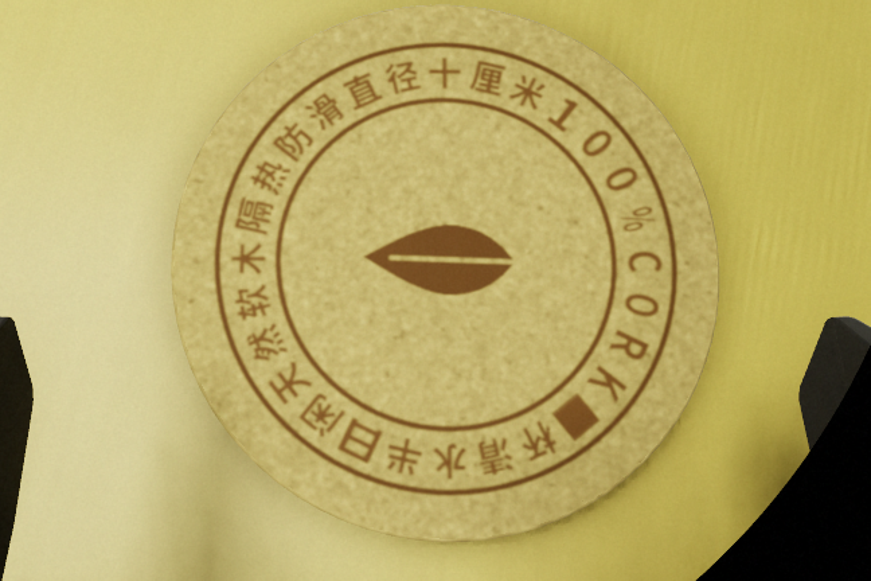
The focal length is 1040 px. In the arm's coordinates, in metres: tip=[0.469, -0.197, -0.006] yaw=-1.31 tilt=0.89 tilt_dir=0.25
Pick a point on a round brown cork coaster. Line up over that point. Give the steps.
Round brown cork coaster: pixel (485, 280)
Going straight down, the gripper lands at: (395, 392)
Gap right in the image ~ 0.016 m
Gap up in the image ~ 0.021 m
Image right, in the arm's axes = (cos(yaw), sin(yaw)) = (cos(-1.31), sin(-1.31)) = (0.258, -0.966)
Image up, in the arm's axes = (-sin(yaw), cos(yaw)) = (0.966, 0.258)
Move = gap right * image right + gap up * image up = 0.016 * (0.258, -0.966) + 0.021 * (0.966, 0.258) = (0.024, -0.010) m
New position = tip + move = (0.469, -0.197) + (0.024, -0.010) = (0.493, -0.207) m
Distance to move = sqrt(0.024**2 + (-0.010)**2) = 0.026 m
Lined up already (within 0.02 m)? 0.026 >= 0.02, so no
